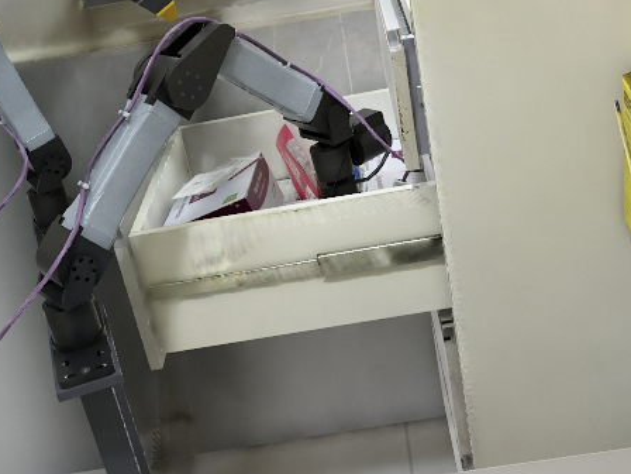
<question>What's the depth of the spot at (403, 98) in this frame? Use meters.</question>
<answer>1.33 metres</answer>
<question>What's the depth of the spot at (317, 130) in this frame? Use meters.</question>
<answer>1.43 metres</answer>
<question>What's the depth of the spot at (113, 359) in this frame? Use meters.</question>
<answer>1.25 metres</answer>
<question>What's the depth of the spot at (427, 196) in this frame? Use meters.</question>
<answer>1.41 metres</answer>
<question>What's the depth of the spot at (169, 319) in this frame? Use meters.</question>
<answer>1.50 metres</answer>
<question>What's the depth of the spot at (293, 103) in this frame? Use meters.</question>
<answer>1.39 metres</answer>
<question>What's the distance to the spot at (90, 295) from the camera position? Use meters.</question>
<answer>1.24 metres</answer>
